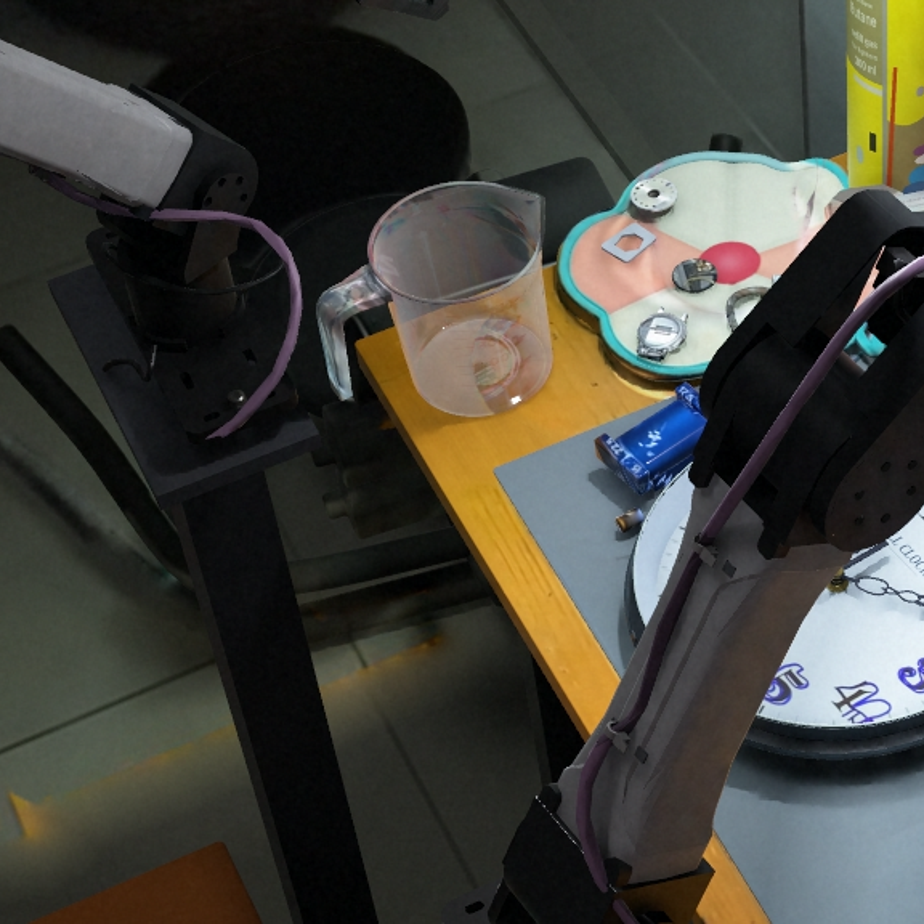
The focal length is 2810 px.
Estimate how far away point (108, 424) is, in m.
2.93
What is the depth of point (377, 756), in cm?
263.5
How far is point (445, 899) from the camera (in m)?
2.53
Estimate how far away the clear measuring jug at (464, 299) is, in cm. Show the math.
True span ~ 13.6 cm
Edges: (316, 307), (545, 295)
Span in pixels = sqrt((545 - 316)**2 + (307 - 295)**2) = 229 px
Distance from the camera = focal length * true span / span in pixels = 2810 * 13.6 / 229 = 166.9 cm
